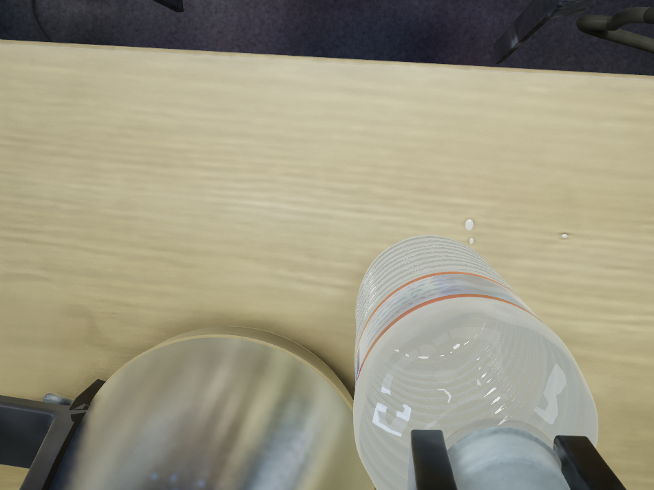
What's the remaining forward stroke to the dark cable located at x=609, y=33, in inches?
12.7 in
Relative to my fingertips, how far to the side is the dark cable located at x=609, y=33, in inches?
right by 4.8 in
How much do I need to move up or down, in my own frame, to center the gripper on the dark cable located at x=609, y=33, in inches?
up by 5.3 in
